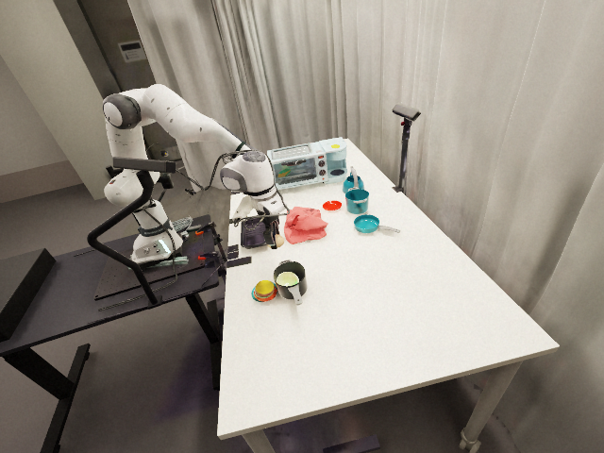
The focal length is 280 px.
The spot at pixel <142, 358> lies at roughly 1.81 m from the camera.
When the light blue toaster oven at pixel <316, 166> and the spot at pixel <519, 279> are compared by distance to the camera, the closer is the spot at pixel <519, 279>.
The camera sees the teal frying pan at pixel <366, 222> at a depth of 1.32 m.
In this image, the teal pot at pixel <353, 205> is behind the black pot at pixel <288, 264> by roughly 0.30 m.
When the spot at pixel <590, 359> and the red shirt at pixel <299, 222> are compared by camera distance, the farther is the red shirt at pixel <299, 222>.
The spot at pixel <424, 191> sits 1.50 m from the camera.
